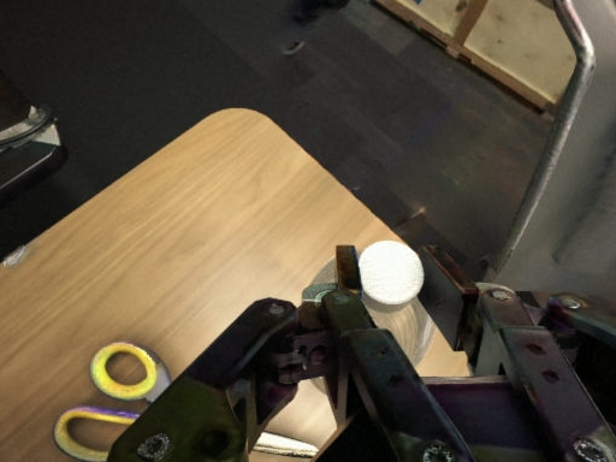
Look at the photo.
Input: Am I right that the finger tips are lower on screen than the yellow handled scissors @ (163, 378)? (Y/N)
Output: N
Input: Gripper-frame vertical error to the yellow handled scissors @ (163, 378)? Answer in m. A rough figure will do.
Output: 0.16 down
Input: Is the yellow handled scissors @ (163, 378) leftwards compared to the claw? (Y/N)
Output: Y
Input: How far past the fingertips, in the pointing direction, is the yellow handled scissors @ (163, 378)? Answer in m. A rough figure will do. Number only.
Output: 0.13
